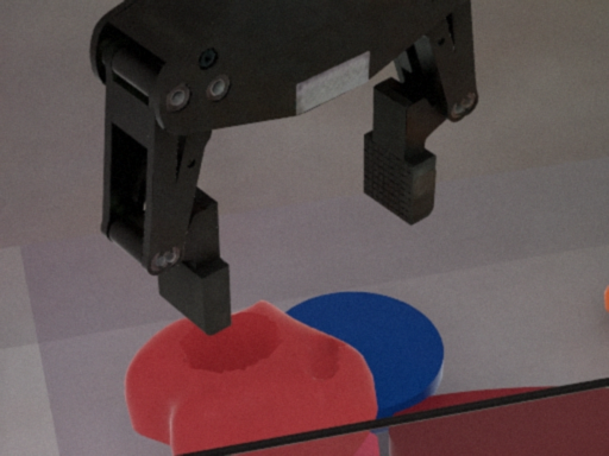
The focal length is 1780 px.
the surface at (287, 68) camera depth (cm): 37.3
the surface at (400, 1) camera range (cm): 38.7
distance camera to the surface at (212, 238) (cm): 39.4
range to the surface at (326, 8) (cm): 37.2
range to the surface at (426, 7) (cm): 39.4
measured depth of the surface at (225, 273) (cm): 39.8
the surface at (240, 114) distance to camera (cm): 37.1
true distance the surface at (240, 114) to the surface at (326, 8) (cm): 2.9
